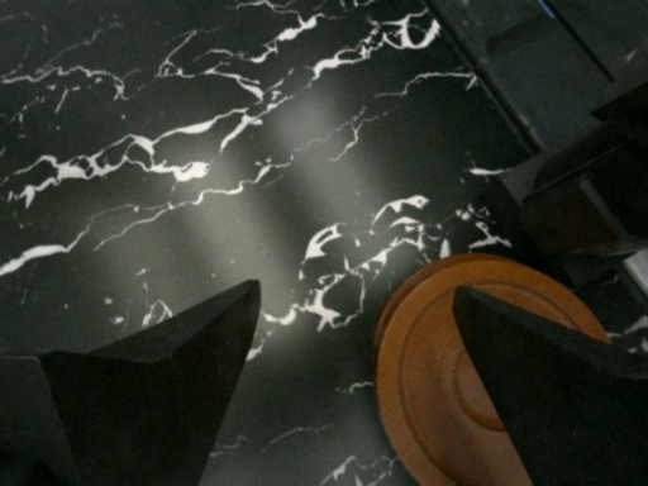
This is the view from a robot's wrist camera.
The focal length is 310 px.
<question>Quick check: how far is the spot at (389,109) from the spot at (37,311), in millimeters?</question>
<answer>231</answer>
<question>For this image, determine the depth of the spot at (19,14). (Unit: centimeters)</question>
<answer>20.6</answer>
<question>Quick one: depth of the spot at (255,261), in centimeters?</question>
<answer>17.3</answer>
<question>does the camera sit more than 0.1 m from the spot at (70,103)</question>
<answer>Yes</answer>
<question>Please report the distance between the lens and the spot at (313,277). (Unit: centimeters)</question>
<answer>17.1</answer>
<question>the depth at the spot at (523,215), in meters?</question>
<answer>0.147</answer>
